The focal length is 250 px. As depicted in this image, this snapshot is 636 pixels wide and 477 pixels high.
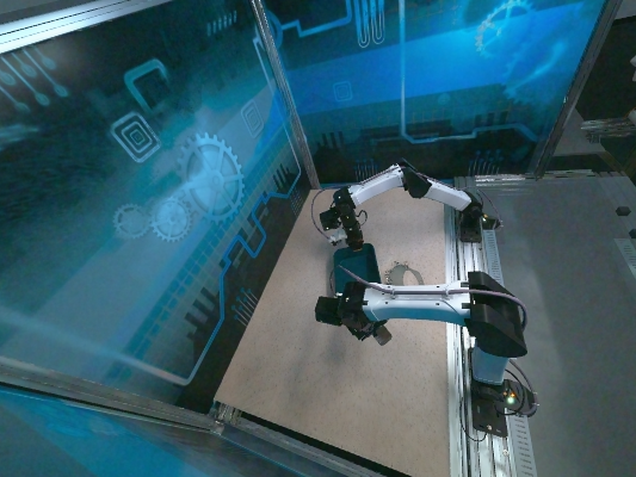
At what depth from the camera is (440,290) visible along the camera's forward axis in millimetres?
432

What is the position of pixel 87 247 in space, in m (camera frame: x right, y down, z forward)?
(-0.471, 0.018, 0.507)

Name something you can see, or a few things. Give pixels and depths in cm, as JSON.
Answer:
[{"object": "metal plate", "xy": [399, 277], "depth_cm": 96.3}]

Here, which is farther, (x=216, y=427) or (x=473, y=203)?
(x=473, y=203)

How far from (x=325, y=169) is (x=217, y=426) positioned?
48.81 inches

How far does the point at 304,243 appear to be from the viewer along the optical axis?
3.979 ft

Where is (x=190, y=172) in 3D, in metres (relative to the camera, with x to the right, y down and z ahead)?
(-0.373, -0.193, 0.731)

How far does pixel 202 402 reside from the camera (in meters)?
0.797

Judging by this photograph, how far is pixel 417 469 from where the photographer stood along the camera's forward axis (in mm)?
615

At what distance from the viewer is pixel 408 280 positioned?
0.949m

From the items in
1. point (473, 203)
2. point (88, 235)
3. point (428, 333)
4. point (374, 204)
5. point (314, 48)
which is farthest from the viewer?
point (374, 204)

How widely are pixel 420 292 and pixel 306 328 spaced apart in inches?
22.97

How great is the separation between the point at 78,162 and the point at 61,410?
17.34 inches

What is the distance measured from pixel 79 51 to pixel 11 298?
0.471 meters

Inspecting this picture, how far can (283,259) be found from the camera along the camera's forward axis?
3.875ft

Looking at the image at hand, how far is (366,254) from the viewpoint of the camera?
106.1cm

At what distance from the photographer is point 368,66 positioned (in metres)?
1.008

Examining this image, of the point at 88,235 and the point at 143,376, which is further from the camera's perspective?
the point at 143,376
